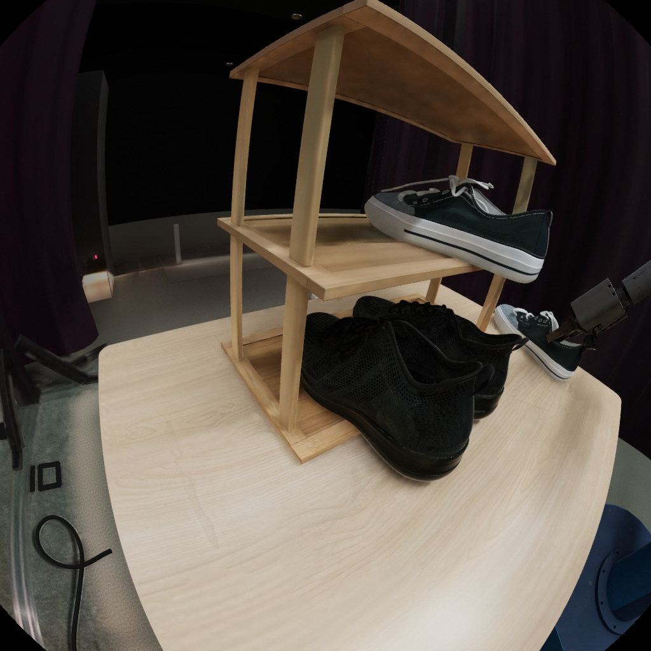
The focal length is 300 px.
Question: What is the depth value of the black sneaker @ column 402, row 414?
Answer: 247 millimetres

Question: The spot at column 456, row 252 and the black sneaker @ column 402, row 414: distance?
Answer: 179 millimetres

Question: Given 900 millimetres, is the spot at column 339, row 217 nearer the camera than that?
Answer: yes

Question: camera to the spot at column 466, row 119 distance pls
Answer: 298 millimetres

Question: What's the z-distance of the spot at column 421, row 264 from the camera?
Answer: 252 millimetres

